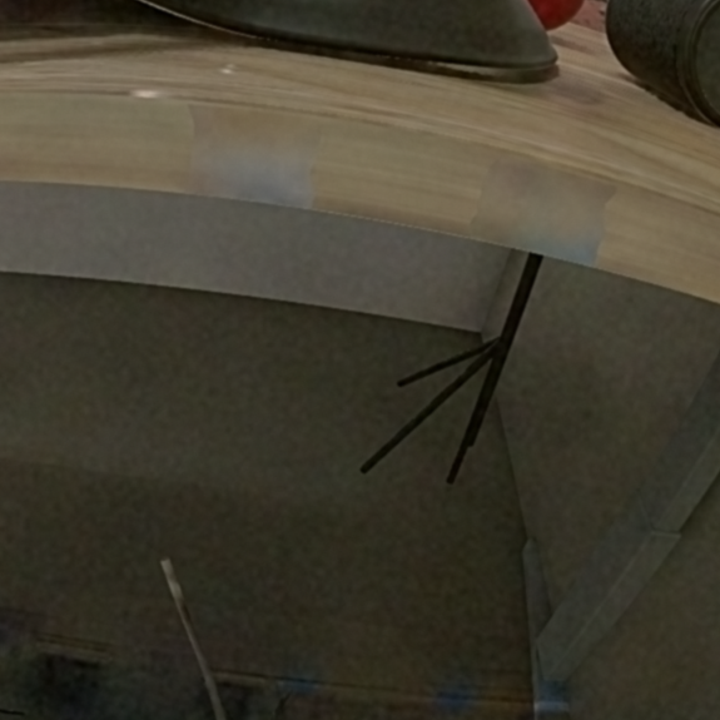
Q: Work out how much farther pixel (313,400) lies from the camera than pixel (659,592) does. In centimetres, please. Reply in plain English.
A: Measured from the camera, pixel (313,400) sits behind pixel (659,592) by 69 cm.
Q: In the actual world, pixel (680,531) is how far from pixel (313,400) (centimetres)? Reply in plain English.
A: The Euclidean distance from pixel (680,531) to pixel (313,400) measures 87 cm.
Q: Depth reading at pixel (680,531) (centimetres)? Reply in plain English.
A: Relative to the camera, pixel (680,531) sits at a depth of 77 cm.
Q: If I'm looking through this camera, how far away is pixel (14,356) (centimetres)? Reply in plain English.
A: Pixel (14,356) is at a depth of 143 cm.
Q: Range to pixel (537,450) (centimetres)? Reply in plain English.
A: Seen from the camera, pixel (537,450) lies at a depth of 130 cm.
